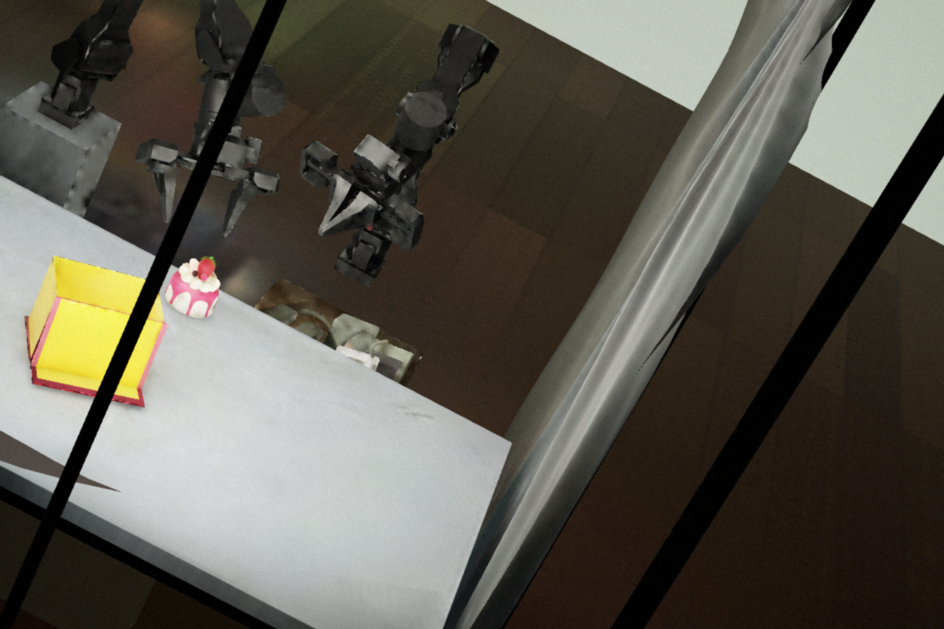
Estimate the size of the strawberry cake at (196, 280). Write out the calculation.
Actual size ≈ 8.3 cm
Edges: (183, 313), (207, 256)
Apparent size = √((207 - 183)² + (313 - 256)²) = 62 px
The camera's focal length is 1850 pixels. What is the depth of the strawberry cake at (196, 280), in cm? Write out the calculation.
Depth = focal length · actual size / apparent size = 1850 · 8.3 / 62 = 247.7 cm
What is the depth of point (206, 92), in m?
2.485
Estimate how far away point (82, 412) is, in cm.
217.5
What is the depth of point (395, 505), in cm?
231.2
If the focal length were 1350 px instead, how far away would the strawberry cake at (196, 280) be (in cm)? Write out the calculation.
Depth = focal length · actual size / apparent size = 1350 · 8.3 / 62 = 180.7 cm
